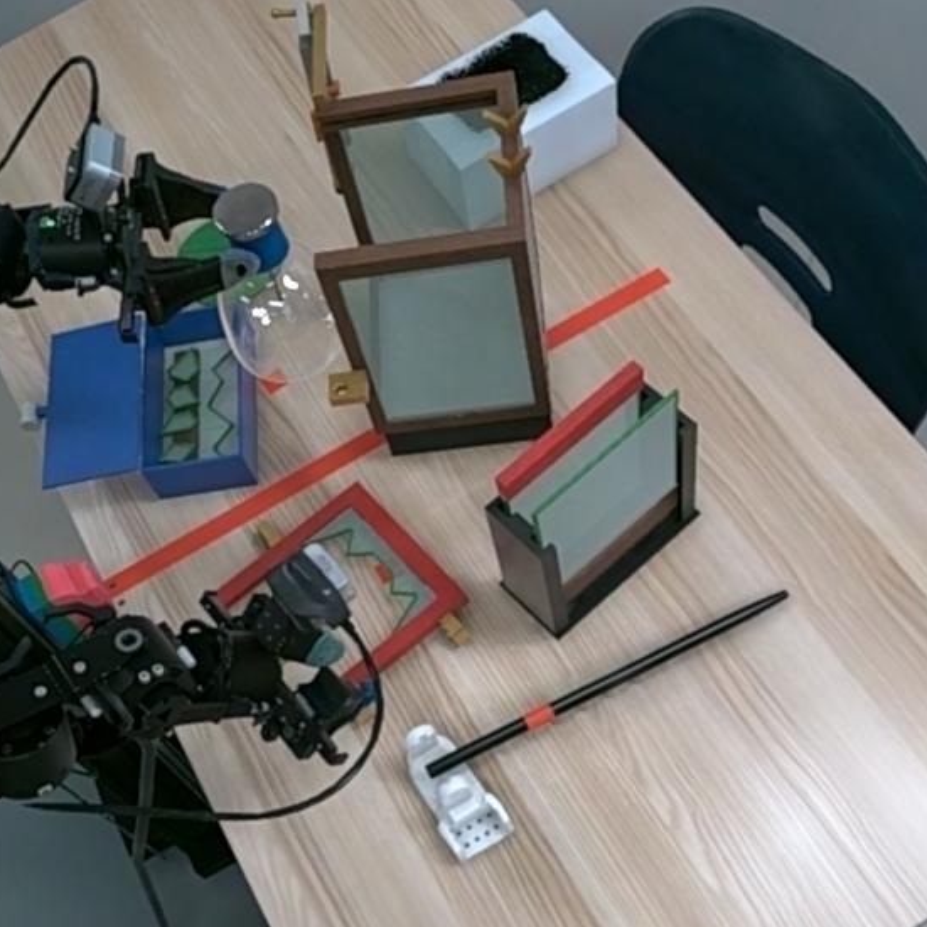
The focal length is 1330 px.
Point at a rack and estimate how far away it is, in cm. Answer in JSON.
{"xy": [521, 560], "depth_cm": 92.8}
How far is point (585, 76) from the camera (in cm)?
113.1
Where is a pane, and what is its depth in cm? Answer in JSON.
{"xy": [597, 498], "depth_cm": 90.7}
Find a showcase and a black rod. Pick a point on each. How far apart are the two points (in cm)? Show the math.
Showcase: pixel (469, 351), depth ≈ 96.3 cm
Black rod: pixel (646, 663), depth ≈ 95.9 cm
Offset across the image ≈ 25.9 cm
Depth offset = 96.3 - 95.9 = 0.4 cm
Total distance = √(offset across the image² + depth offset²) = √(25.9² + 0.4²) = 25.9 cm
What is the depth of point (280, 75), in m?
1.309
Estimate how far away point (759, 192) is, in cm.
118.5
